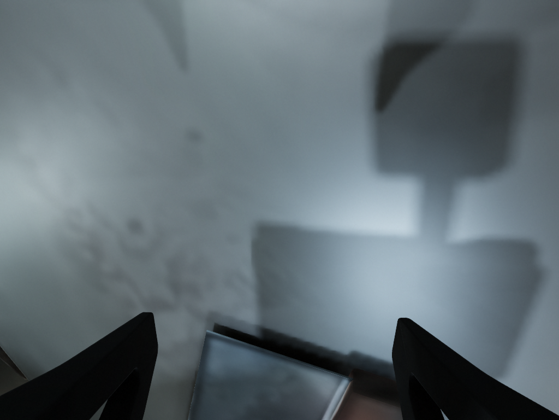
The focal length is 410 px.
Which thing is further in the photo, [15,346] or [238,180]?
[15,346]

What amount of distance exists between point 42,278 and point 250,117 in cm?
16.0

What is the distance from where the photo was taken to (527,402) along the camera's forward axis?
0.069m

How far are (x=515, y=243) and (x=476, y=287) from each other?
0.026 meters

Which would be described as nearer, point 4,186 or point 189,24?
point 189,24

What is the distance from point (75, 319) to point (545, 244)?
0.246 meters

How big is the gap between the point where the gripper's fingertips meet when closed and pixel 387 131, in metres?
0.085

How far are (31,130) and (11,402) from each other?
152 millimetres

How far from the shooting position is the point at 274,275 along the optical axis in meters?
0.197

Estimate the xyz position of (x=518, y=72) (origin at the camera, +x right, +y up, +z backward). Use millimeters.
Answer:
(79, 45, -135)

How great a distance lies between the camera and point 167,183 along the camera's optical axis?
0.601ft

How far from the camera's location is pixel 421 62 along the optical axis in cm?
13.9

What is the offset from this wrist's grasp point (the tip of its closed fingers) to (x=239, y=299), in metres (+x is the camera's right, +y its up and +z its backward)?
(-0.019, -0.012, -0.094)

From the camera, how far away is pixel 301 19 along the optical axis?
14.0cm

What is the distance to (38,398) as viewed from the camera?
67mm

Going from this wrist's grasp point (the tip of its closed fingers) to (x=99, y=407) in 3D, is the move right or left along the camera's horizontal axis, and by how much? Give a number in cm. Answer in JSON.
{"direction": "left", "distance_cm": 3.5}

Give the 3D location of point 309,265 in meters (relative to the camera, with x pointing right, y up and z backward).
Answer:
(0.014, -0.026, -0.190)

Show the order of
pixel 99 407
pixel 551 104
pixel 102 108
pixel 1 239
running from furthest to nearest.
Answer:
pixel 1 239 > pixel 102 108 > pixel 551 104 > pixel 99 407

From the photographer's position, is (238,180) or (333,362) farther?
(333,362)

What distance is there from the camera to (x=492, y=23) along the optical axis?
0.426 ft

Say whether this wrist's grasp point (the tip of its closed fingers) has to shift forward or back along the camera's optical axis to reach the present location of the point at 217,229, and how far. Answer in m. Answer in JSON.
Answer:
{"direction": "forward", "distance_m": 0.075}

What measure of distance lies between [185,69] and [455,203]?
0.386 feet

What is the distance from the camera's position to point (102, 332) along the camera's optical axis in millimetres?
244

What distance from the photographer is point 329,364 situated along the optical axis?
0.219 m

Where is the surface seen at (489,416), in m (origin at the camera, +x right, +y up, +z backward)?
(0.034, -0.033, -0.066)

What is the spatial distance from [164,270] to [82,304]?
64 millimetres

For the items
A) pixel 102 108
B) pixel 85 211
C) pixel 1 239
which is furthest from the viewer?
pixel 1 239
